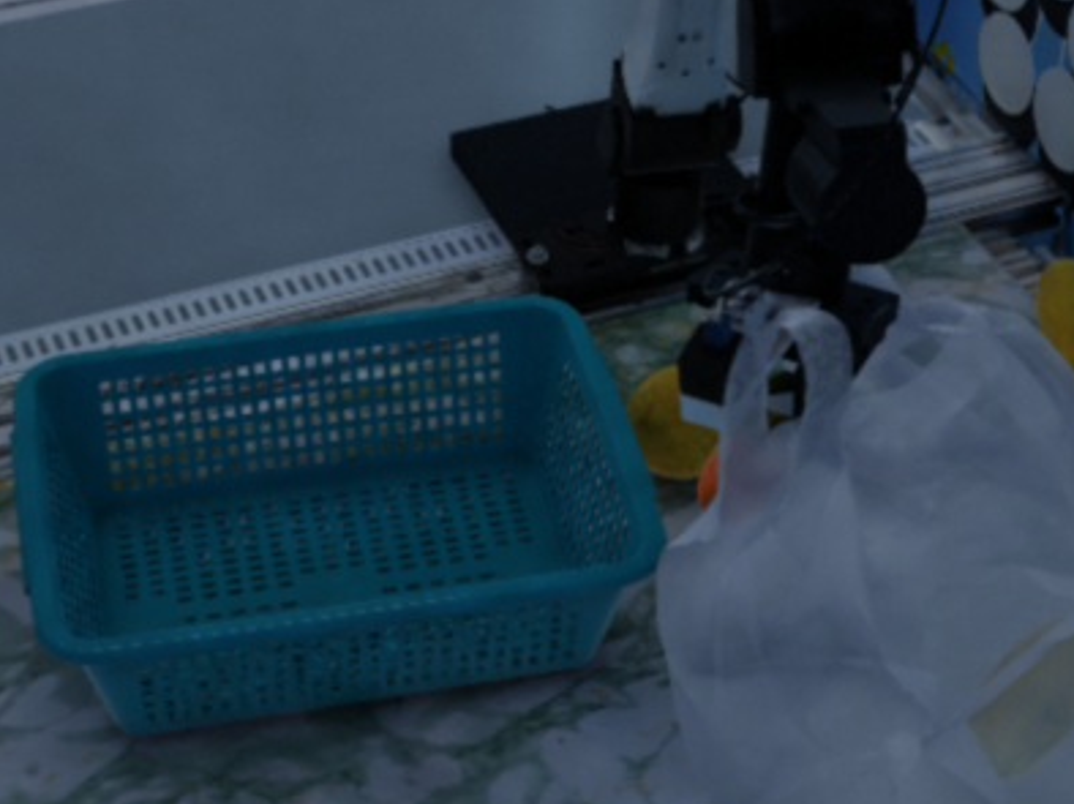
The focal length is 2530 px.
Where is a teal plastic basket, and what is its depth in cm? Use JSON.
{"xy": [64, 407], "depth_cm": 154.0}
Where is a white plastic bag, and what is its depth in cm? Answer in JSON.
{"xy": [993, 576], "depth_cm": 129.3}
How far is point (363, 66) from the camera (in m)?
1.991
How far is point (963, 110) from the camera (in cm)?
196.7
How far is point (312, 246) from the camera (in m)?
1.804
